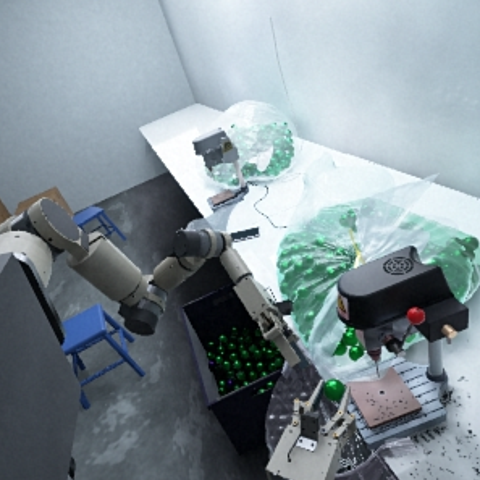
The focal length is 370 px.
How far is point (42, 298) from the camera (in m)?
0.551
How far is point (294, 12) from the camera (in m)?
1.763
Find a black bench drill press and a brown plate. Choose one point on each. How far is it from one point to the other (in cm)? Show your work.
Black bench drill press: pixel (411, 301), depth ≈ 59.0 cm
Brown plate: pixel (383, 391), depth ≈ 77.3 cm
Gap across the image ≈ 21.0 cm
Depth gap = 77.3 − 59.0 = 18.3 cm
Straight-line distance = √(gap across the image² + depth gap²) = √(21.0² + 18.3²) = 27.9 cm
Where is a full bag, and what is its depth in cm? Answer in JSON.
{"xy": [267, 131], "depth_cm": 193.5}
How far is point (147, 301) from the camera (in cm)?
90.6
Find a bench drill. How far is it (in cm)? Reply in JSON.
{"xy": [214, 152], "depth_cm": 175.1}
